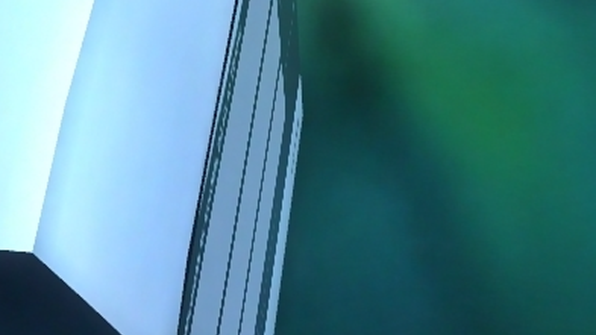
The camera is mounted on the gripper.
> Give the 3D distance separating pixel [463, 128] and pixel [257, 235]. Report lengths in centimetres. Just the number.
19.4
> Find the distance between pixel [463, 128] and the camera. Report lengths in centimetres. Just the number.
55.0
> Please estimate how far pixel [125, 20] lies from pixel [545, 49]. Report lengths in centimetres. Just the number.
39.0
> Can you tell me whether pixel [257, 235] or pixel [114, 134] is closer to the camera?
pixel [114, 134]
> Okay, pixel [225, 246] versus pixel [545, 49]: which one's closer to the camera?
pixel [225, 246]
> what is distance of pixel [125, 20] to the camera
Report lengths in centimetres. Just the number.
22.9
